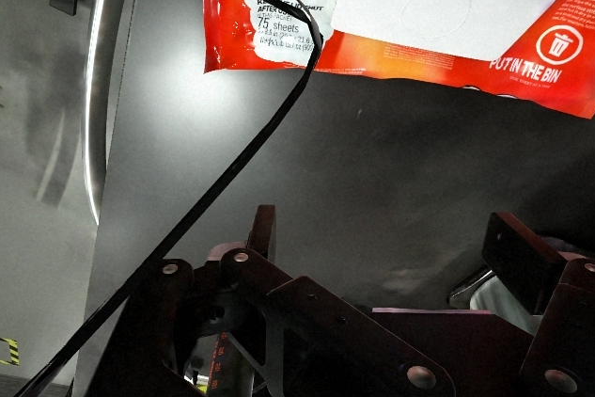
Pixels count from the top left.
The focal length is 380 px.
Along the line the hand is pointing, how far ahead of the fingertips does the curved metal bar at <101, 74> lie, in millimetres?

about 260 mm

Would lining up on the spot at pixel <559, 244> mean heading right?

yes

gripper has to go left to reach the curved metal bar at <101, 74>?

yes

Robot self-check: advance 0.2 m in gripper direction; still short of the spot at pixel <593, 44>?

no

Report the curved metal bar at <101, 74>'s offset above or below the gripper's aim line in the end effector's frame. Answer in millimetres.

up: 32 mm

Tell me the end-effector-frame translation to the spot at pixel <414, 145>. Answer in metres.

right: 0.069 m, down: 0.021 m, forward: 0.182 m

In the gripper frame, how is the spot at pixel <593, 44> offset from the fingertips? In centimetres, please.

right: 14.6 cm, up: 6.6 cm, forward: 10.0 cm

